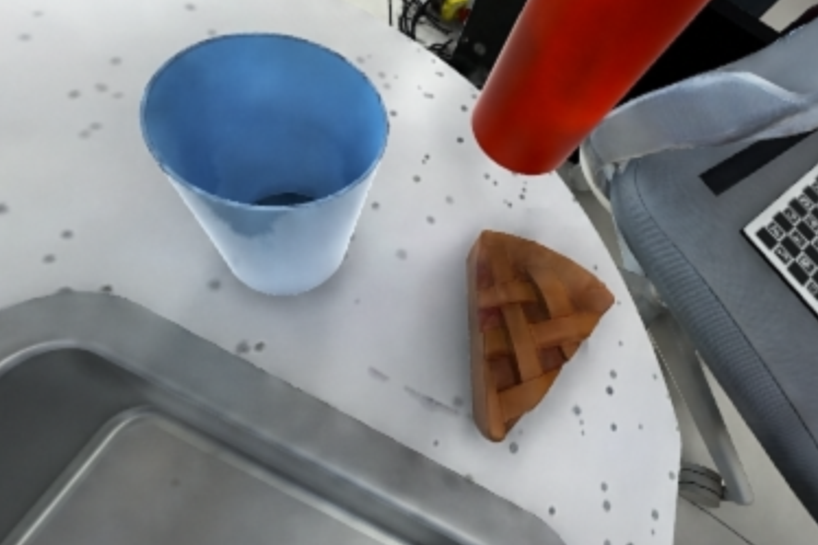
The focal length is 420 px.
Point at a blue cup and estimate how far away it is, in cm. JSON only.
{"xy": [219, 132], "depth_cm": 11.0}
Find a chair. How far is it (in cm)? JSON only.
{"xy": [650, 184], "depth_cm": 40.8}
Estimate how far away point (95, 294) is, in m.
0.118
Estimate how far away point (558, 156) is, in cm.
12.6
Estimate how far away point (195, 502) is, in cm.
15.5
